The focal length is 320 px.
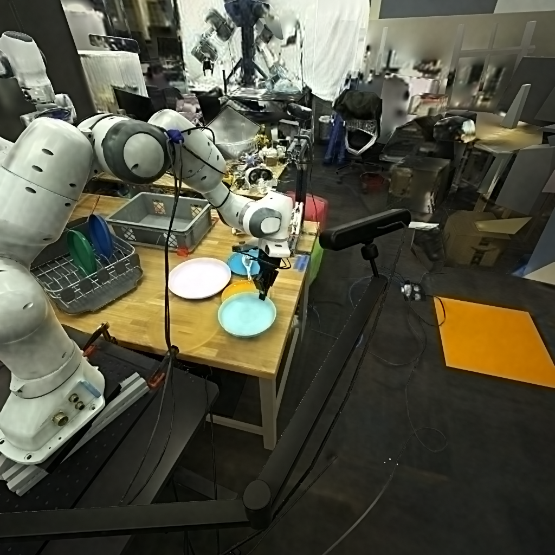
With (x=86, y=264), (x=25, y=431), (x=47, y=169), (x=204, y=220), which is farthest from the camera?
(x=204, y=220)

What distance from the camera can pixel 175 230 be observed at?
1311 mm

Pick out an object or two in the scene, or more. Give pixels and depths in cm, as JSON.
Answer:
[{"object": "light turquoise plate", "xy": [247, 309], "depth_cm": 104.3}, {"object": "pale plate", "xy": [204, 269], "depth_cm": 129.3}, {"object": "blue plate", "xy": [104, 241], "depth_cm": 125.6}]

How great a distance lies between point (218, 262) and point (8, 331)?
871 millimetres

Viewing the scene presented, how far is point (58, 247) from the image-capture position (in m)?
1.246

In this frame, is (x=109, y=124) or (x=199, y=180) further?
(x=199, y=180)

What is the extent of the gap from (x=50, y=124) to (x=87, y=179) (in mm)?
96

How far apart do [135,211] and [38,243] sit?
3.616ft

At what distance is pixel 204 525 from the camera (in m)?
0.289

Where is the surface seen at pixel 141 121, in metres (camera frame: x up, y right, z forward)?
(0.261, -0.229, 0.530)

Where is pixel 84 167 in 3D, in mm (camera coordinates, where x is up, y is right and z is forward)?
(183, -322, 527)

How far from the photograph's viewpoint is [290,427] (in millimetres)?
332

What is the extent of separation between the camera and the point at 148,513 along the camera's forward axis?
294mm

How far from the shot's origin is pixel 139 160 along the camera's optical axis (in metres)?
0.518

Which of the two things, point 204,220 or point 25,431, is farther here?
point 204,220

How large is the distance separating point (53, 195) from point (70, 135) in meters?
0.098

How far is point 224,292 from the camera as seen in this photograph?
1177 mm

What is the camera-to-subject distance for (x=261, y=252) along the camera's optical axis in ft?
3.220
